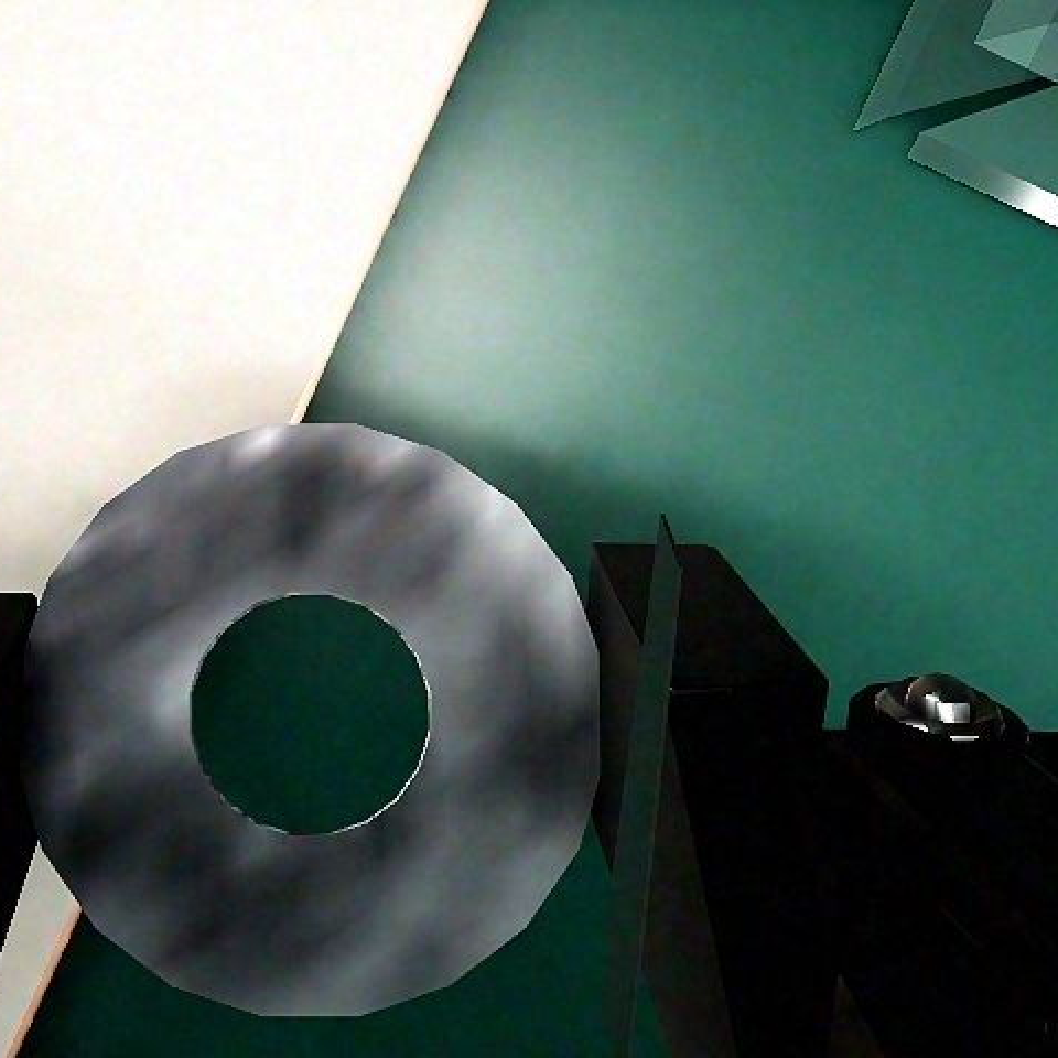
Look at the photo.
Prompt: What's the grasp width for the flat ring in inches? Tell me briefly.
Response: Just about 1.3 inches.

